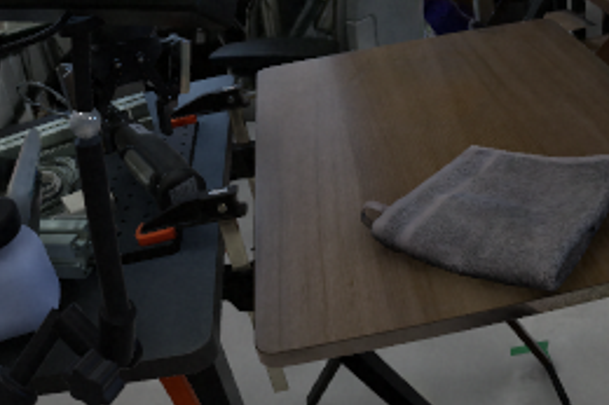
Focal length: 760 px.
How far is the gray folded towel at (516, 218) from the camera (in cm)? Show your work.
Real size ≈ 19.5 cm
Edges: (374, 209), (601, 224)
Size in pixels = sqrt((601 - 374)^2 + (224 - 209)^2) = 227 px
Depth = focal length * real size / size in pixels = 760 * 19.5 / 227 = 65.3 cm
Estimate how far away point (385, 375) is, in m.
0.598
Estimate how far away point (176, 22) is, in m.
0.347
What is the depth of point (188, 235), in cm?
71.0
